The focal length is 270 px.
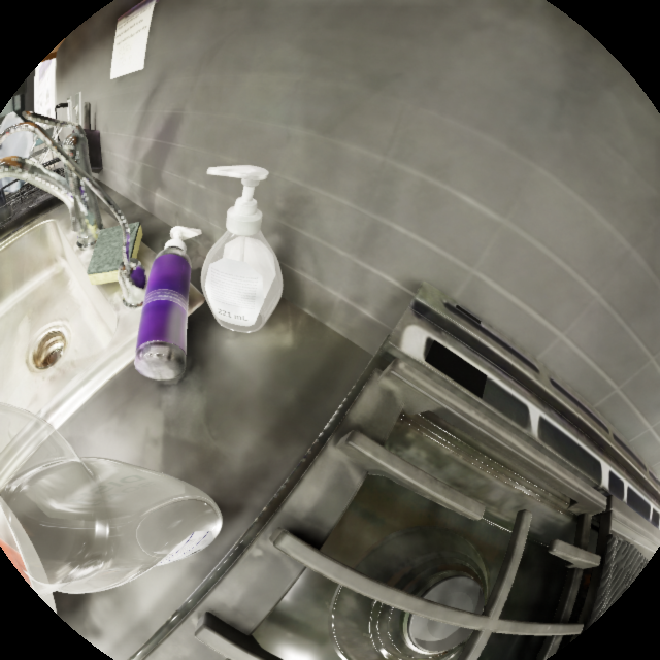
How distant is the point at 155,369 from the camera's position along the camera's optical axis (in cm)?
19.8

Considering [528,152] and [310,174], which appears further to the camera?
[310,174]

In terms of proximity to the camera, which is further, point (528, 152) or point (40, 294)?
point (40, 294)

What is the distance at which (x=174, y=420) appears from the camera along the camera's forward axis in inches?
7.85

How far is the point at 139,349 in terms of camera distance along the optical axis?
0.610 ft

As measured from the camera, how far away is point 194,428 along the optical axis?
0.20 metres

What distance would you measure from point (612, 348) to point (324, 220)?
0.934 ft

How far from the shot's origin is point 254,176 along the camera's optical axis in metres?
0.16

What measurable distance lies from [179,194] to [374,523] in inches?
17.54

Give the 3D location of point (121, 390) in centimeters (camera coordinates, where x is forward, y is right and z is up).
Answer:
(19.8, -19.6, -5.7)

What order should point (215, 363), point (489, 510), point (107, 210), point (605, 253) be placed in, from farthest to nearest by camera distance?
point (107, 210)
point (215, 363)
point (489, 510)
point (605, 253)

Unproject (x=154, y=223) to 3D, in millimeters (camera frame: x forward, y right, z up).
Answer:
(373, -301, 183)

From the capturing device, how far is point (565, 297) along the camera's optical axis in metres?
0.15

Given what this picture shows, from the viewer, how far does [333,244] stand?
0.24 meters

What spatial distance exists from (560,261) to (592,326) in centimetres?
6.5

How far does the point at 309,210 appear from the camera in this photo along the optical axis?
23.5 centimetres

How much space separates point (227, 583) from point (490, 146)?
0.28 meters
